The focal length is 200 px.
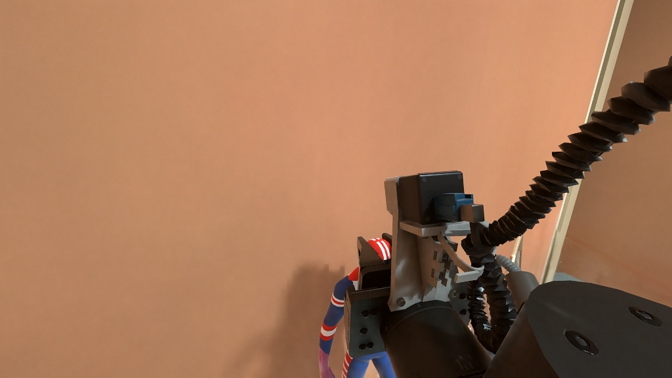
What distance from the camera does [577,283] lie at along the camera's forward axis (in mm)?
66

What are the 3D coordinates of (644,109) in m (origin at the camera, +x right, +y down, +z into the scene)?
(0.068, -0.018, 0.045)

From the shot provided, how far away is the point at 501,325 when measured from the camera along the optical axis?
89 millimetres

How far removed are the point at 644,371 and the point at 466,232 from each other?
0.226 ft

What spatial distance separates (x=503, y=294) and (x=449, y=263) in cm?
3.1

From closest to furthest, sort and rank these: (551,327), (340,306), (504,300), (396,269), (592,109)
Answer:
(551,327)
(504,300)
(396,269)
(340,306)
(592,109)

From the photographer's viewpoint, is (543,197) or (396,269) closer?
(543,197)

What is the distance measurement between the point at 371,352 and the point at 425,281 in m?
0.082

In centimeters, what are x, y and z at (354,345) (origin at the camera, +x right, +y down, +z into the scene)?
(1.4, 11.7, 15.2)

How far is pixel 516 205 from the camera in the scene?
78 millimetres

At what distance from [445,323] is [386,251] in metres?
0.090

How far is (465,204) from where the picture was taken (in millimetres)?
95

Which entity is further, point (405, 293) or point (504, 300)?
point (405, 293)

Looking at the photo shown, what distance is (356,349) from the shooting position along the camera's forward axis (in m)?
0.155

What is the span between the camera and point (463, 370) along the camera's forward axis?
0.102 m

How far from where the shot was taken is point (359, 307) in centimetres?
13.6

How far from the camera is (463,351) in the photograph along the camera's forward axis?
0.109 metres

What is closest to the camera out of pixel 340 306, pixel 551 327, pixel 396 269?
pixel 551 327

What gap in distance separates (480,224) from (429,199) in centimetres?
2.9

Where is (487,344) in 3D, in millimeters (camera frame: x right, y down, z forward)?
(77, 79, 103)

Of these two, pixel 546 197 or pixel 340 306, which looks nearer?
pixel 546 197

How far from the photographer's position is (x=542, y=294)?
6.2cm
